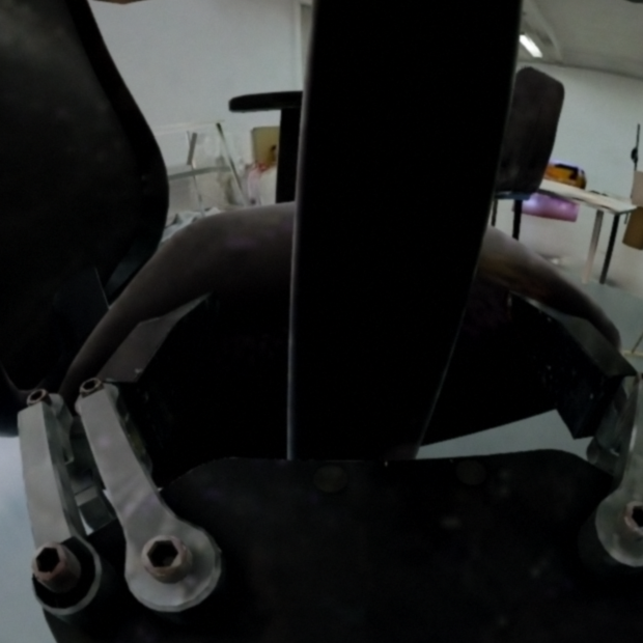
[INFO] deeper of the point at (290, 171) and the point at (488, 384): the point at (290, 171)
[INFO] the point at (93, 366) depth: 22.1 cm
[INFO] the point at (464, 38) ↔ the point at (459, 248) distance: 5.6 cm
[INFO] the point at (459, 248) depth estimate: 9.4 cm
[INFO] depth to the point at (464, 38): 6.5 cm
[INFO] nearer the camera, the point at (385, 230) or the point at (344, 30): the point at (344, 30)
